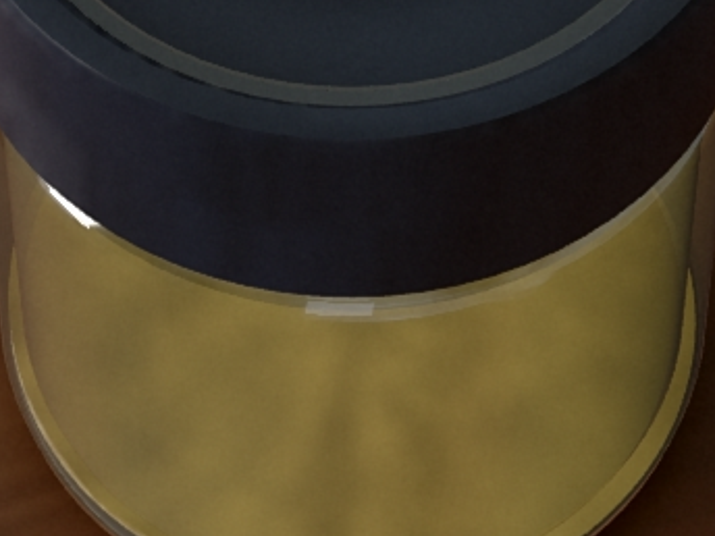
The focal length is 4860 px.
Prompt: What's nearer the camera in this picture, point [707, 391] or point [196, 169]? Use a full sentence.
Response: In the depth comparison of point [707, 391] and point [196, 169], the closer one is point [196, 169].

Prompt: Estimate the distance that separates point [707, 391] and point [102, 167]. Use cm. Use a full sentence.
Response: The actual distance between point [707, 391] and point [102, 167] is close to 11.7 centimeters.

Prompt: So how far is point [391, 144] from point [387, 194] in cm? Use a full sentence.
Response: The vector from point [391, 144] to point [387, 194] has a length of 0.9 centimeters.

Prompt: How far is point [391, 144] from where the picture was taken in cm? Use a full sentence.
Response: In this image, the depth of point [391, 144] is roughly 49.8 centimeters.

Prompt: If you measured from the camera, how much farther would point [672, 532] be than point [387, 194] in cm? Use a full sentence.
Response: The additional distance from the camera to point [672, 532], beyond point [387, 194], is 8.9 centimeters.

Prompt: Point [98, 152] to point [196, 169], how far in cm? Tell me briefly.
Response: Between point [98, 152] and point [196, 169], the distance is 1.3 centimeters.

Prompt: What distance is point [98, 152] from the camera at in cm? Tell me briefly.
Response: The photo places point [98, 152] at a depth of 51.4 centimeters.

